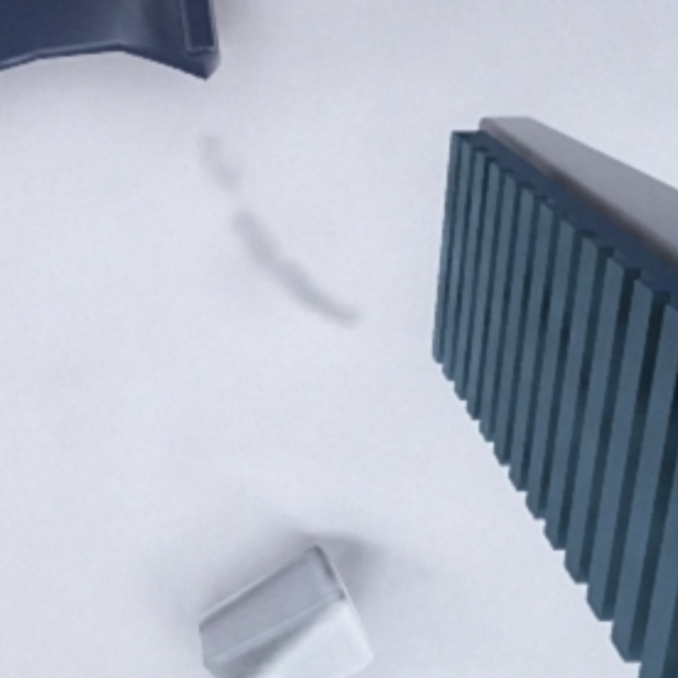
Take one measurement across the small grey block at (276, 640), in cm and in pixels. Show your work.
True span ≈ 2.2 cm
Edge pixels: (211, 676), (351, 600)
Apparent span = √((351 − 211)² + (676 − 600)²) = 159 px
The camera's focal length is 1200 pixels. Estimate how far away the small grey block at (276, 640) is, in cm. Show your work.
Distance from the camera = focal length × true span ÷ apparent span = 1200 × 2.2 ÷ 159 = 16.6 cm
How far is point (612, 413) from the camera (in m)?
0.074
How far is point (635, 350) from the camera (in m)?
0.069
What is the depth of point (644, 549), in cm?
6.8
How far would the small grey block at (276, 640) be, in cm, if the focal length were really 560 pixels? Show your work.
Distance from the camera = focal length × true span ÷ apparent span = 560 × 2.2 ÷ 159 = 7.7 cm
